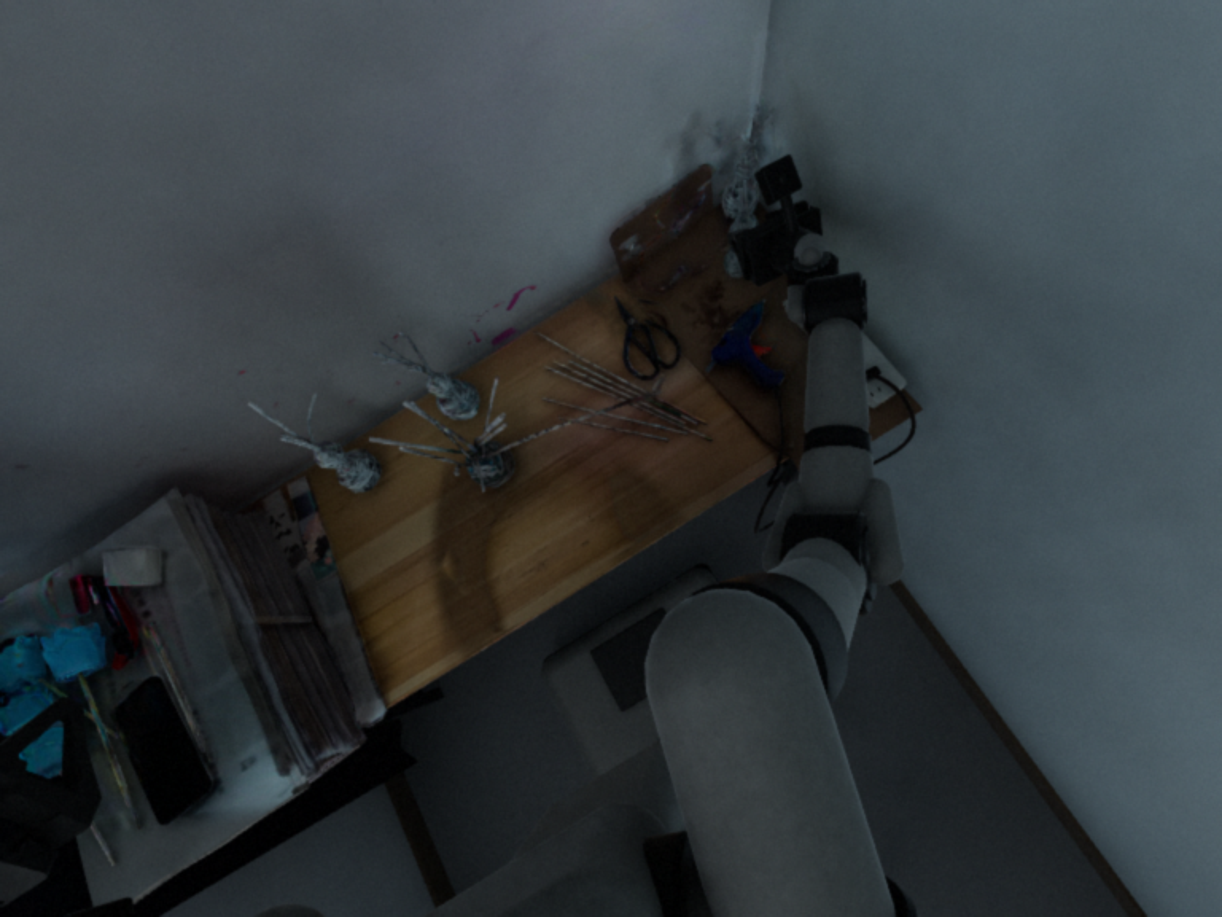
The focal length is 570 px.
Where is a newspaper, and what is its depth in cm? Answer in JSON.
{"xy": [309, 577], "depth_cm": 88.4}
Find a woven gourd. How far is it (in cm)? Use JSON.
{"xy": [347, 467], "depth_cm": 85.8}
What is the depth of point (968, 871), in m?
1.288
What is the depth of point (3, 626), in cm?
75.8
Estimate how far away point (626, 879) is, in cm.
25.5
